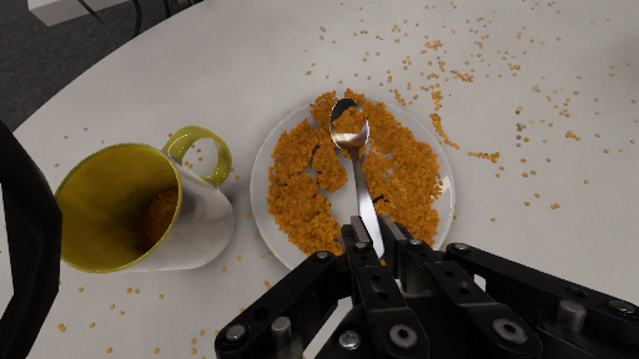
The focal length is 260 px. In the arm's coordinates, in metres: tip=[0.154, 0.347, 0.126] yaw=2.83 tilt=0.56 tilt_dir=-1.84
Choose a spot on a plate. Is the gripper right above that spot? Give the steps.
Plate: at (261, 206)
Where the gripper would land: (356, 239)
Offset right in the image: about -0.085 m
Offset up in the image: about 0.036 m
Image right, in the arm's axes = (cos(yaw), sin(yaw)) = (cos(2.83), sin(2.83)) = (-0.952, 0.307)
Image up, in the arm's axes = (-sin(yaw), cos(yaw)) = (-0.307, -0.952)
Move = offset right * image right + offset up * image up = -0.085 * (-0.952, 0.307) + 0.036 * (-0.307, -0.952) = (0.070, -0.060) m
New position = tip + move = (0.154, 0.347) + (0.070, -0.060) = (0.224, 0.287) m
Length of the move = sqrt(0.070^2 + (-0.060)^2) = 0.092 m
Lined up (within 0.02 m)? 0.092 >= 0.02, so no
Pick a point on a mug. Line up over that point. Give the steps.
Mug: at (104, 205)
Where the gripper would land: (356, 239)
Offset right in the image: about -0.191 m
Offset up in the image: about 0.033 m
Image right, in the arm's axes = (cos(yaw), sin(yaw)) = (cos(2.83), sin(2.83)) = (-0.952, 0.307)
Image up, in the arm's axes = (-sin(yaw), cos(yaw)) = (-0.307, -0.952)
Move = offset right * image right + offset up * image up = -0.191 * (-0.952, 0.307) + 0.033 * (-0.307, -0.952) = (0.172, -0.090) m
New position = tip + move = (0.154, 0.347) + (0.172, -0.090) = (0.326, 0.257) m
Length of the move = sqrt(0.172^2 + (-0.090)^2) = 0.194 m
Already lined up (within 0.02 m)? 0.194 >= 0.02, so no
